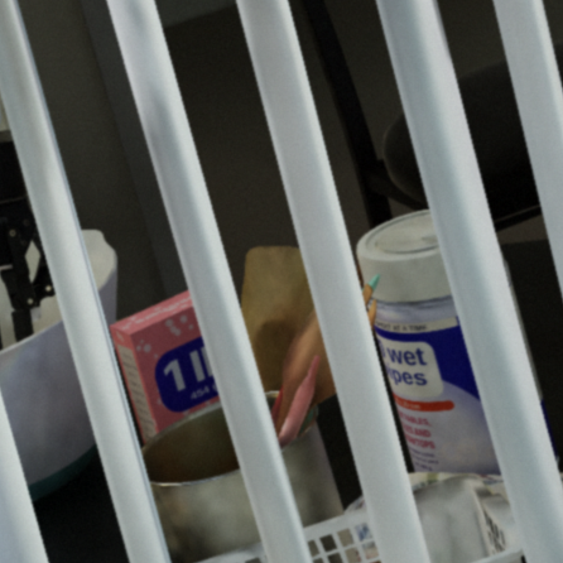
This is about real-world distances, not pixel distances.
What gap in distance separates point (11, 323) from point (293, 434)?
63.0cm

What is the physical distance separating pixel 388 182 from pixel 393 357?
6.301 feet

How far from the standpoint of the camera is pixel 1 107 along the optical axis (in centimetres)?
335.5

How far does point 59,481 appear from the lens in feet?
11.138

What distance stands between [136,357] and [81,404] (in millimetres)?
133

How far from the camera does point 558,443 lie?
322.7 centimetres

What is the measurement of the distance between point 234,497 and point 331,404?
51.5cm

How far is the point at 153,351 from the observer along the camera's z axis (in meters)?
3.258

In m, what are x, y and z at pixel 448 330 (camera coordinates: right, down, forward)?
(0.125, 0.036, 3.095)

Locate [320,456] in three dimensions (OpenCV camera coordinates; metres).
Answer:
(0.028, 0.125, 2.968)

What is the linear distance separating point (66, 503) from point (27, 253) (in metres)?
0.253

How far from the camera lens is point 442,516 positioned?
293.5 centimetres

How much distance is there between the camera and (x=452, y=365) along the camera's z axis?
10.187 feet

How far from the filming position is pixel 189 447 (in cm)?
304.8

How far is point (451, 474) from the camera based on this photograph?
311.3 cm

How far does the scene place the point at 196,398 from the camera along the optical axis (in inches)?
129.28

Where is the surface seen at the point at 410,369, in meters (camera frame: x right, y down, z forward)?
(0.097, 0.066, 3.119)
